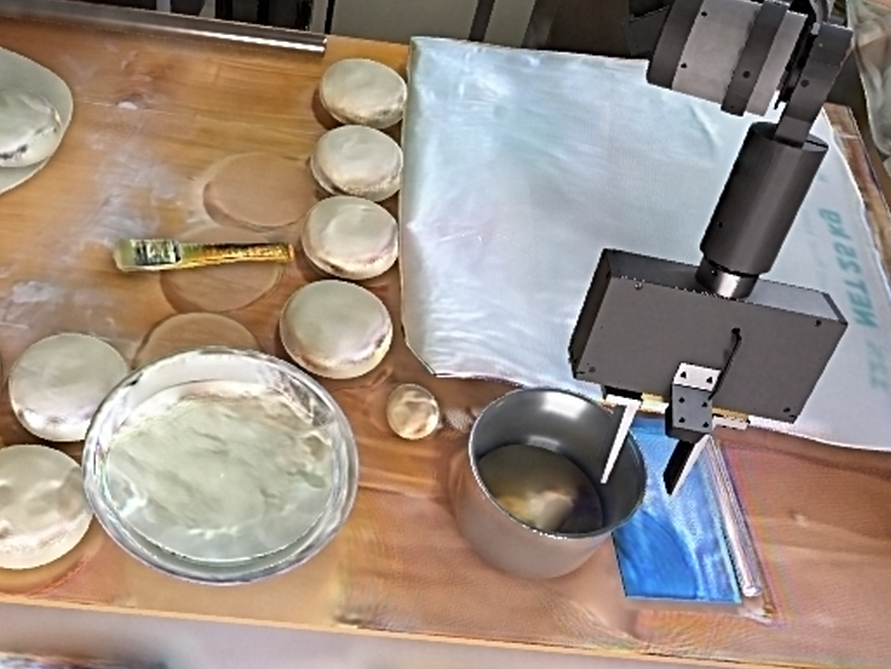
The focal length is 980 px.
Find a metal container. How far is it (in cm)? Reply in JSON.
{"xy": [551, 501], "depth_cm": 79.1}
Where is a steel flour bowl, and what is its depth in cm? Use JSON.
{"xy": [240, 466], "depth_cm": 76.8}
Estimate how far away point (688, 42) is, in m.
0.572
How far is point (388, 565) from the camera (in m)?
0.762
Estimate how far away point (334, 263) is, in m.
0.922
